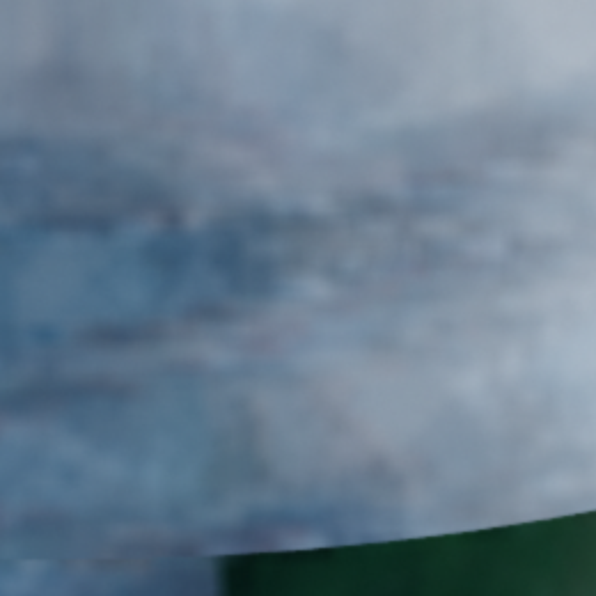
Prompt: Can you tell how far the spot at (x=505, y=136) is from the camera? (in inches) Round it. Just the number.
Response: 1

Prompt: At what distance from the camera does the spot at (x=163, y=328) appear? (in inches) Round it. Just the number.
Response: 1

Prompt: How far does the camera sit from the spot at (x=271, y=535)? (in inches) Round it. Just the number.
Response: 1

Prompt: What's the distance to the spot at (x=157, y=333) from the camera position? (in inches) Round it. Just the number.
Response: 1

